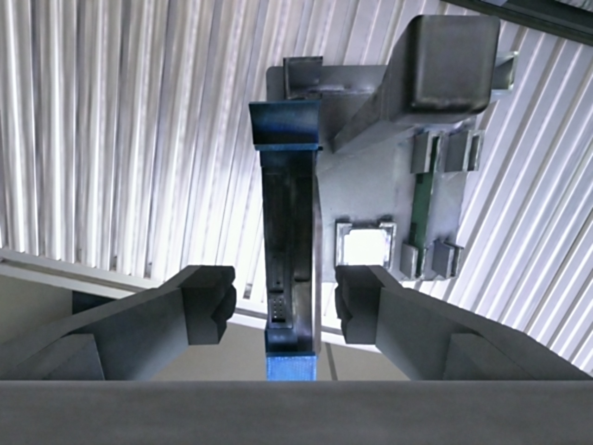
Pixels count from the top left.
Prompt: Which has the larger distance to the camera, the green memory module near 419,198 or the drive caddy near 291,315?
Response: green memory module

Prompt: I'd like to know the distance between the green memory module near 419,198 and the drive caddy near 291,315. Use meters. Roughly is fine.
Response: 0.19

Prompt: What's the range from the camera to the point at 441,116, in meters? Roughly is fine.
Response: 0.06

